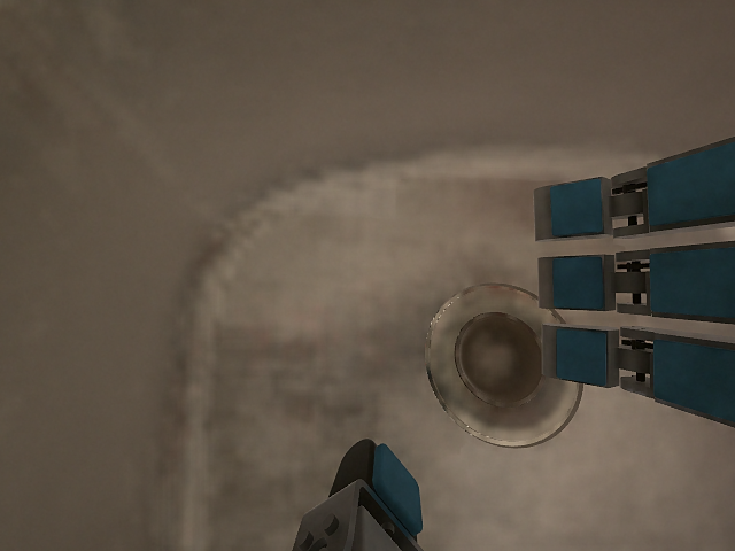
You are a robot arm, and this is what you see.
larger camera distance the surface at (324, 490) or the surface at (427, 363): The surface at (427, 363).
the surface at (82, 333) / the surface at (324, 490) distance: 13 cm.
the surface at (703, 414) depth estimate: 10 cm.
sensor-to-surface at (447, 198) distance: 22 cm.
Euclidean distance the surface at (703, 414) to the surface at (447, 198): 17 cm.
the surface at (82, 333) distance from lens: 13 cm.
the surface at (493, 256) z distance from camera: 21 cm.
